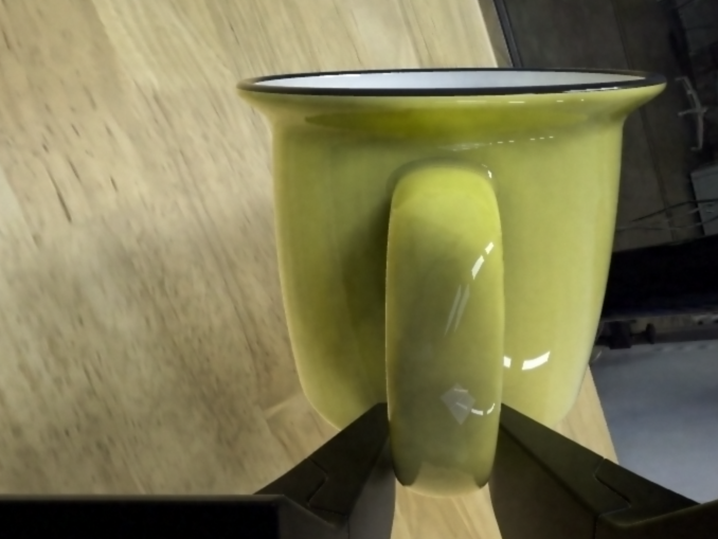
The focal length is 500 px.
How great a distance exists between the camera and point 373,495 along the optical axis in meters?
0.072

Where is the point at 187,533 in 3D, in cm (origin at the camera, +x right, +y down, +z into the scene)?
(-1.2, 1.9, 3.6)

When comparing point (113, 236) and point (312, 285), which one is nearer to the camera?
point (312, 285)

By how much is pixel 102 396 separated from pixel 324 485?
140 millimetres

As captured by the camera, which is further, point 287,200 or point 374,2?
point 374,2

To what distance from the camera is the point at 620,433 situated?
4.711ft

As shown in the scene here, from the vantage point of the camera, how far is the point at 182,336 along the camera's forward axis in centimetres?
19.8

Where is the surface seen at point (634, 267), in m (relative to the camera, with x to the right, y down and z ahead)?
(0.762, -0.006, 1.318)

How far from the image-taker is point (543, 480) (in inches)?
2.69

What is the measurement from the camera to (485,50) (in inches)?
16.28

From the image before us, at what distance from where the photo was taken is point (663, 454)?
1270 millimetres

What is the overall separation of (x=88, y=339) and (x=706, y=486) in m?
1.395

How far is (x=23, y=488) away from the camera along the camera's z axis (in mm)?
157

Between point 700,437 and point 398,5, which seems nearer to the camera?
point 398,5

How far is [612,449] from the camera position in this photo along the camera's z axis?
45.7 cm

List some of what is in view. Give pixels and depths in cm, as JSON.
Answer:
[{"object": "yellow mug", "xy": [508, 252], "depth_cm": 9.2}]

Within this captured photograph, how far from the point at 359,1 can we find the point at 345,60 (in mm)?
48

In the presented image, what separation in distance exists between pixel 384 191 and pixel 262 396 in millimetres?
150
